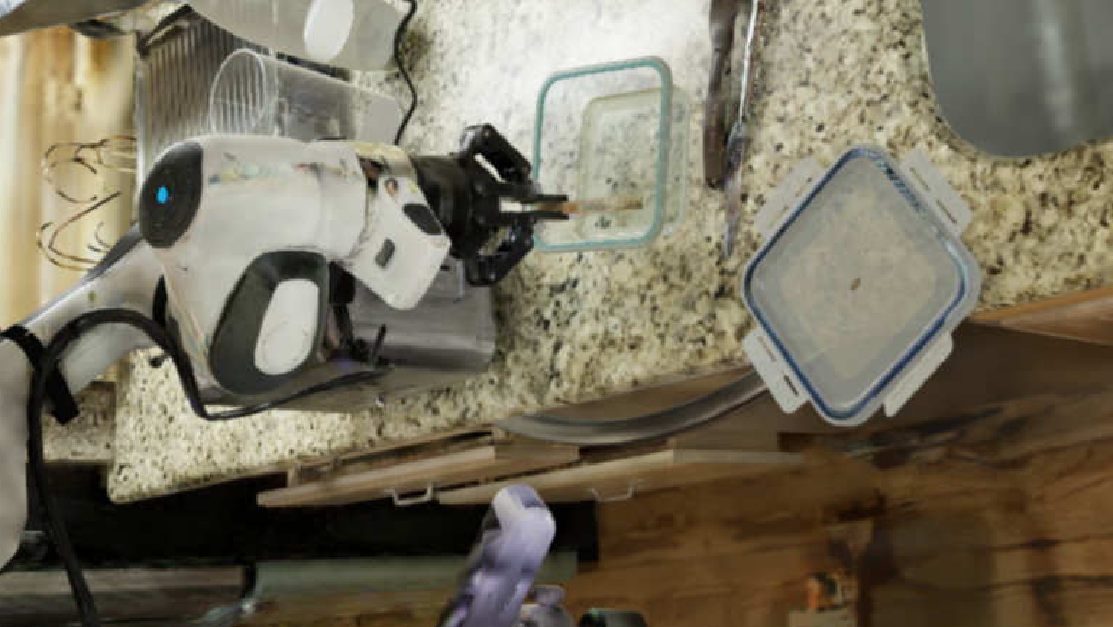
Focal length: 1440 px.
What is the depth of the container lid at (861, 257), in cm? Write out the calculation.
Real size ~ 21.6 cm
Opposite edges: (861, 143), (861, 422)
Apparent size = 422 - 143 = 279 px
Depth = focal length * real size / apparent size = 1440 * 21.6 / 279 = 111.5 cm
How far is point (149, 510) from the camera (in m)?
1.878
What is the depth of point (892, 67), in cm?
113.3
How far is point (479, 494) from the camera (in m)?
2.125
